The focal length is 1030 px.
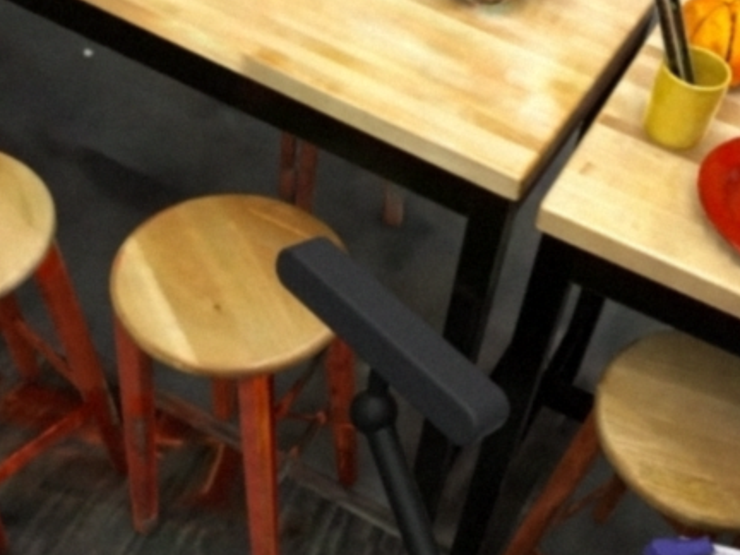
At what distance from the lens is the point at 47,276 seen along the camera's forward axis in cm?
156.8

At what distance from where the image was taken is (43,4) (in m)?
1.50

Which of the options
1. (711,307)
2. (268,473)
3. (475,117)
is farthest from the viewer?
(268,473)

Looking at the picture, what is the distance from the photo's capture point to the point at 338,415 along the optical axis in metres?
1.80

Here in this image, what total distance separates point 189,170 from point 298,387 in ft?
3.63

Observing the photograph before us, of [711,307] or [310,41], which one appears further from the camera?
[310,41]

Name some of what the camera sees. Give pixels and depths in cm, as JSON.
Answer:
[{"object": "yellow cup", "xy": [686, 103], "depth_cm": 122.3}]

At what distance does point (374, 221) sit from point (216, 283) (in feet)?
3.48

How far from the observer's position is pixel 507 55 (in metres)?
1.38

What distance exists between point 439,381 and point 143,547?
4.717 feet

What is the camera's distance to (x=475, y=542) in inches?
70.31

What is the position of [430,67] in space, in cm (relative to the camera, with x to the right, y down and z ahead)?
(8.1, -27.0, 134.4)

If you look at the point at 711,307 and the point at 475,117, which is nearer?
the point at 711,307

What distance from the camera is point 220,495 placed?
196.8 cm

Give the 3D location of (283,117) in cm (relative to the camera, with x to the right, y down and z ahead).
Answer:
(-11.1, -21.0, 139.1)

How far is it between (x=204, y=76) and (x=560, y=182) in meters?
0.51

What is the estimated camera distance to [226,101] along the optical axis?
1430 millimetres

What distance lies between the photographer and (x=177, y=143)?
102.78 inches
